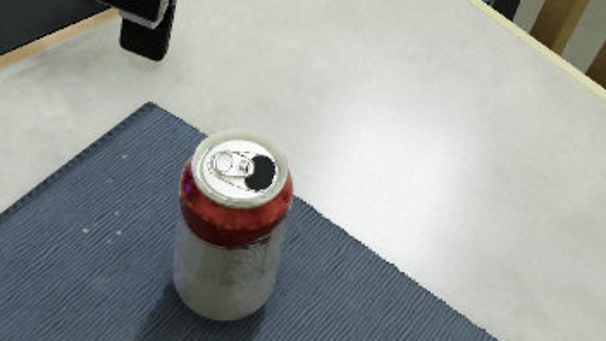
The can is how far from the camera, in cm? Roughly is fine.
=> 49 centimetres
the can how wide
I need it in cm. Roughly is fine.
=> 6 centimetres
